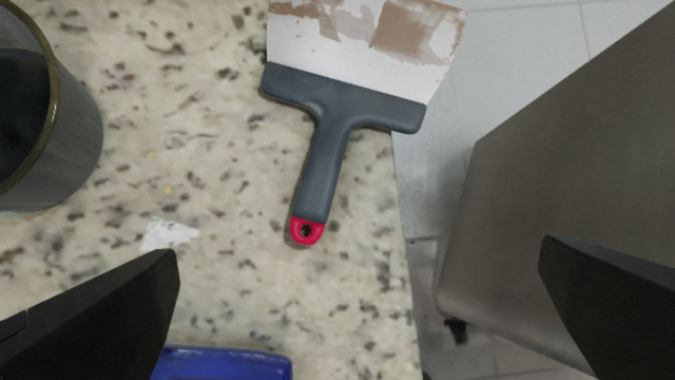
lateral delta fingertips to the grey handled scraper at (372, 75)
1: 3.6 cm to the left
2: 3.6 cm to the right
2
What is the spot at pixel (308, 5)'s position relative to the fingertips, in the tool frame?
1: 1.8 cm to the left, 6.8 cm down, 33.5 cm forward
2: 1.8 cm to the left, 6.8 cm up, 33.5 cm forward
2
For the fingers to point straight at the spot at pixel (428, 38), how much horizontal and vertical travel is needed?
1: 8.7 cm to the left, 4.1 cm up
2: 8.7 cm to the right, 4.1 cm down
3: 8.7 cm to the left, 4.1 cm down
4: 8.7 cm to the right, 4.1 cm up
4
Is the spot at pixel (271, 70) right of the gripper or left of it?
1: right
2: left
2
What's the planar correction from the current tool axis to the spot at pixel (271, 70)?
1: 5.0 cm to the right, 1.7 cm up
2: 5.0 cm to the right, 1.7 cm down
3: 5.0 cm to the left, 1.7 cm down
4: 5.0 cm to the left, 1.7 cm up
4
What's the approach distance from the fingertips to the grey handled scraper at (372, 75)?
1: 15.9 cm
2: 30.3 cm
2
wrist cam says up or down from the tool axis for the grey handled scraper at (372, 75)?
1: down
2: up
2
